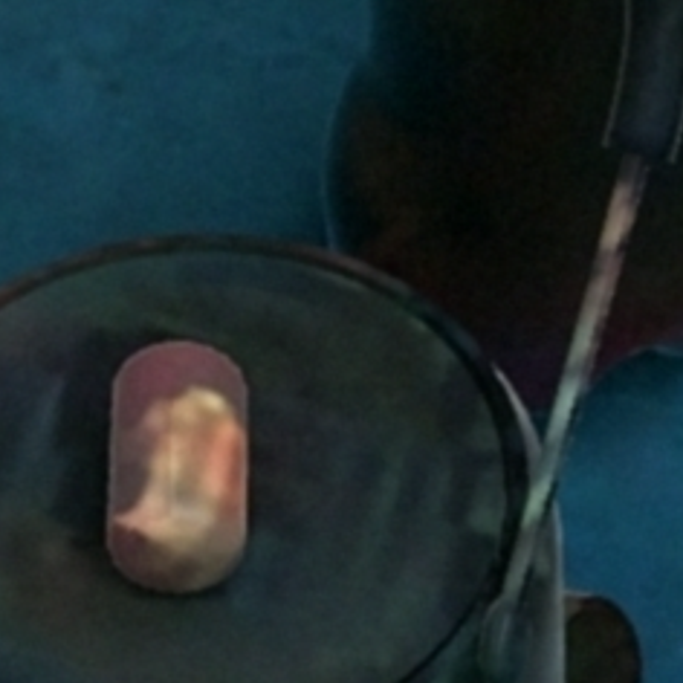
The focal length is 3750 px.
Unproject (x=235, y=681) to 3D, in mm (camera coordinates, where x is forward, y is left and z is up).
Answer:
(366, 10, -33)

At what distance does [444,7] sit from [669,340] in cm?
5.7

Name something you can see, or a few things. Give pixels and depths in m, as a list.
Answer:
- pot lid (204, 574): 0.366 m

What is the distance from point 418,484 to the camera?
380mm

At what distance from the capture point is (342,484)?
378mm

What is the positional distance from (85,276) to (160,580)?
0.049 m

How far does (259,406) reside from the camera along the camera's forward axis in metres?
0.384

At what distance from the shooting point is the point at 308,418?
38.3cm

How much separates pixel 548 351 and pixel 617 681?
0.058 m

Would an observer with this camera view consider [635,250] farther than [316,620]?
Yes

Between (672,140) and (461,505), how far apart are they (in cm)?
4.6

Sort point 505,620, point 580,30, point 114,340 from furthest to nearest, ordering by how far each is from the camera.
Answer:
point 580,30
point 114,340
point 505,620

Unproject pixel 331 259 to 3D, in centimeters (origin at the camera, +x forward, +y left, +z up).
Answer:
(40.3, 0.1, 0.9)

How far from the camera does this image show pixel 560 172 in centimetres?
44.6

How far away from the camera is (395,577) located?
1.222 feet

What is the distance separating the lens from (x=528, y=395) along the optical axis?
465 millimetres

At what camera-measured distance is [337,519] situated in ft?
1.231

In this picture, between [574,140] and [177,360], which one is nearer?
[177,360]
